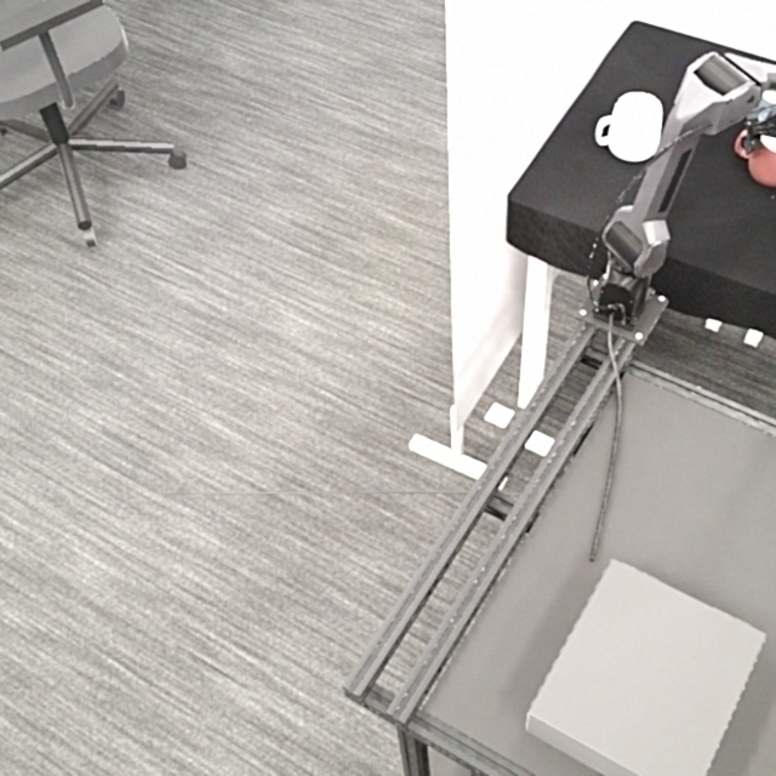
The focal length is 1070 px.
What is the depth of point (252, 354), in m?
2.725
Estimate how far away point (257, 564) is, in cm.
237.9
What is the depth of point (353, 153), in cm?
315.2
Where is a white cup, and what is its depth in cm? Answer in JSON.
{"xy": [640, 119], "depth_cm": 203.5}
